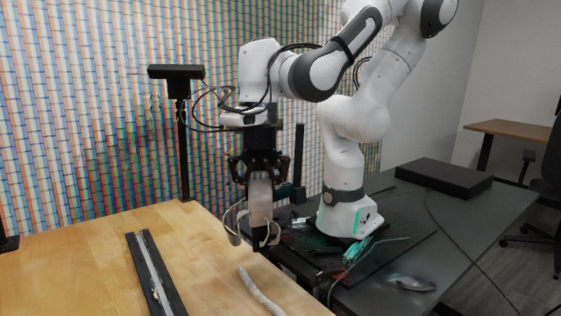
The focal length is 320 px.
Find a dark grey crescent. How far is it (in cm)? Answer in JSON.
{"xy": [432, 287], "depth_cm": 78.0}
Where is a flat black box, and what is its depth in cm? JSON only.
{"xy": [453, 183], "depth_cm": 132.6}
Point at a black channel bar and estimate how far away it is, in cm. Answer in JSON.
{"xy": [165, 297], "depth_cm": 74.3}
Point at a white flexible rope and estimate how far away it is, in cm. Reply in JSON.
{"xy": [257, 293], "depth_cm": 74.6}
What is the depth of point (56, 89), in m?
1.151
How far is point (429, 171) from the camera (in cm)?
145.4
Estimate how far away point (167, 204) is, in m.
1.194
